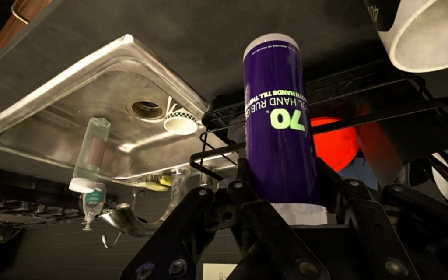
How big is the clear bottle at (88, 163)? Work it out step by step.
Actual span ≈ 21.3 cm
Edges: (80, 191), (102, 117)
Apparent span = √((102 − 80)² + (191 − 117)²) = 77 px
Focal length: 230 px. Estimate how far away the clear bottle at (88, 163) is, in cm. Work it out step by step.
Depth = focal length × actual span ÷ apparent span = 230 × 21.3 ÷ 77 = 63.6 cm
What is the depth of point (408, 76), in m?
0.231
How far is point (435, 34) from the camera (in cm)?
20.0
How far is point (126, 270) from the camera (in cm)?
7.1
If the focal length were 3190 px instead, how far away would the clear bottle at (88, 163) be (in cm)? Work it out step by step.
Depth = focal length × actual span ÷ apparent span = 3190 × 21.3 ÷ 77 = 882.4 cm
